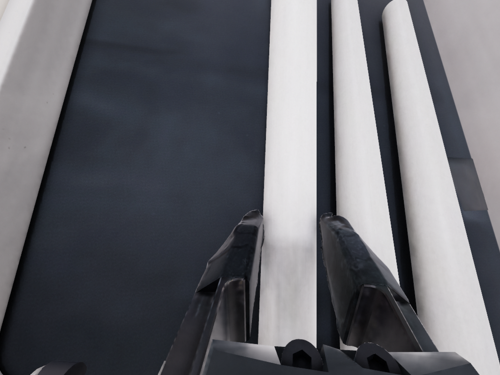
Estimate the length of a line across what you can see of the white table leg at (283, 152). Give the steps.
Real span ~ 3.1 cm
Endpoints: (265, 152), (316, 152)
Span in pixels = 316 - 265 = 51 px
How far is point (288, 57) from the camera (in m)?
0.123
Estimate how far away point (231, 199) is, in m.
0.155
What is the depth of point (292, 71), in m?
0.120
